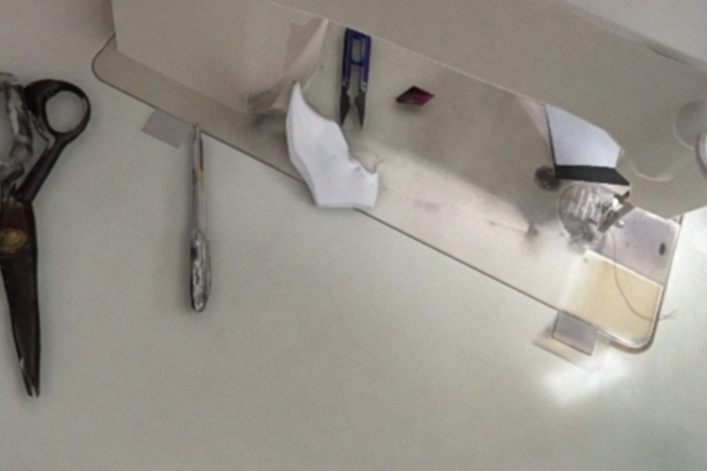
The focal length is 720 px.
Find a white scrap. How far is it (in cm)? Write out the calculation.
Position in the image: (349, 189)
Edges: (287, 117), (363, 208)
Size in the image = √((363 − 287)² + (208 − 117)²) = 119 px
Physical size ≈ 9.1 cm
Depth = focal length × physical size ÷ size in the image = 720 × 9.1 ÷ 119 = 55.1 cm
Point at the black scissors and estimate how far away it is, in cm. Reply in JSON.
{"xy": [14, 247], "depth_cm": 47.2}
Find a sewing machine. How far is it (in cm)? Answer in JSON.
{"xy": [581, 11], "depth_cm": 36.9}
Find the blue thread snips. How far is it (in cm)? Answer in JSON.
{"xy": [346, 59], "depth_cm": 59.7}
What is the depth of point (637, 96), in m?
0.39
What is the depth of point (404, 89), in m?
0.60
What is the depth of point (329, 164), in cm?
53.9
